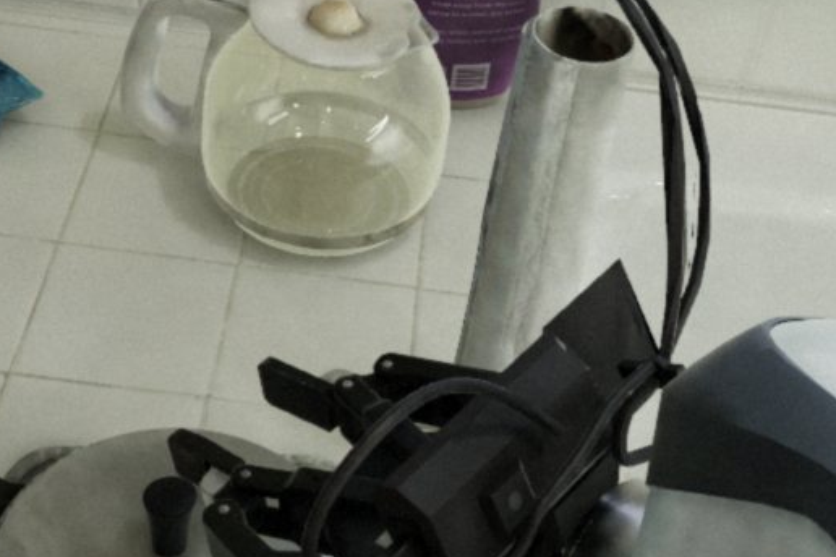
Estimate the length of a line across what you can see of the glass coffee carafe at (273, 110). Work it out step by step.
Real size ≈ 21.2 cm
Edge pixels: (121, 110), (449, 110)
Apparent size = 449 − 121 = 328 px
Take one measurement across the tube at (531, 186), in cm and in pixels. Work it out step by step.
Real size ≈ 4.9 cm
Edge pixels: (491, 178), (599, 202)
Apparent size = √((599 − 491)² + (202 − 178)²) = 111 px
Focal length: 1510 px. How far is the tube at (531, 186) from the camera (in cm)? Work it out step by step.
Depth = focal length × real size ÷ apparent size = 1510 × 4.9 ÷ 111 = 66.7 cm
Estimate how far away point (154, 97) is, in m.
0.956
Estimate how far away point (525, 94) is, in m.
0.640
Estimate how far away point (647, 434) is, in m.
1.099
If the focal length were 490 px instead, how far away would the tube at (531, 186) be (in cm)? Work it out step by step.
Depth = focal length × real size ÷ apparent size = 490 × 4.9 ÷ 111 = 21.6 cm
